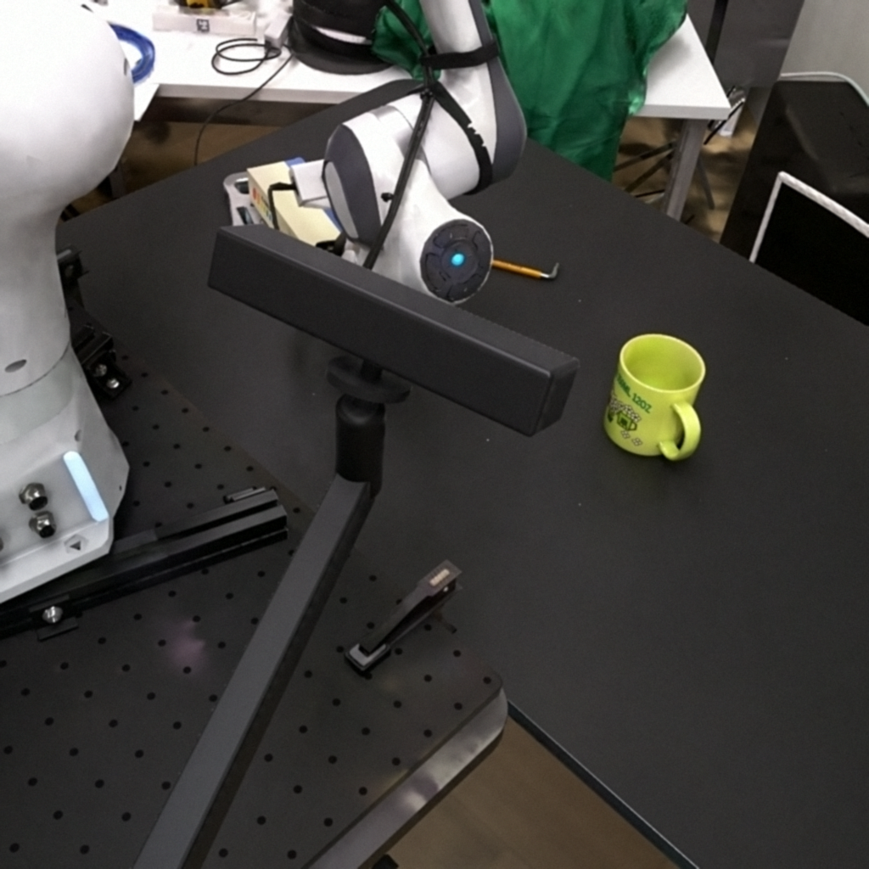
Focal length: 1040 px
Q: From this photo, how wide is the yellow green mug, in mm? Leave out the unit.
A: 84
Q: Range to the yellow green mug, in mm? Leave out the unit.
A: 1113
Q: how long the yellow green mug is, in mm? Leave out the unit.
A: 125
